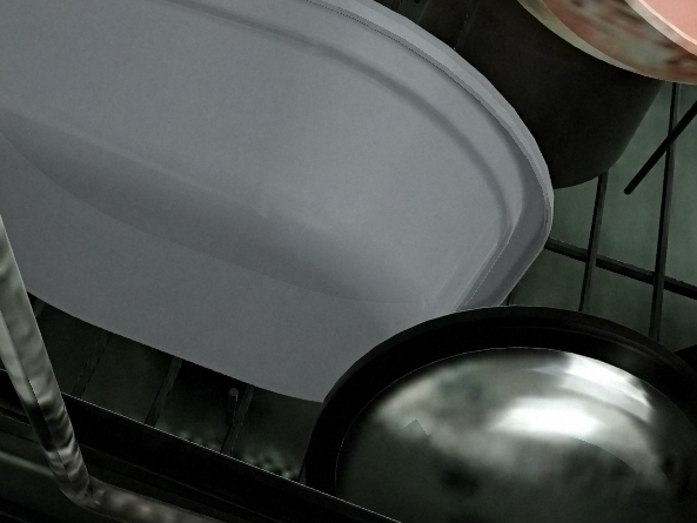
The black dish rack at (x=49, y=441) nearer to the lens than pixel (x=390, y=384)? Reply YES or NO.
YES
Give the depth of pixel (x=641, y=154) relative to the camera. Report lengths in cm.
The depth is 35.5 centimeters.
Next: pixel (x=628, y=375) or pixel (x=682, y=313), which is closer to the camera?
Closer: pixel (x=628, y=375)
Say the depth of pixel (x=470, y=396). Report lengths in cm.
Roughly 14.3 centimeters.
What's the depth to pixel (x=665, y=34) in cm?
I'd estimate 17.9 centimeters.
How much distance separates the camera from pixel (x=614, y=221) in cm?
It's roughly 33.6 centimeters from the lens.
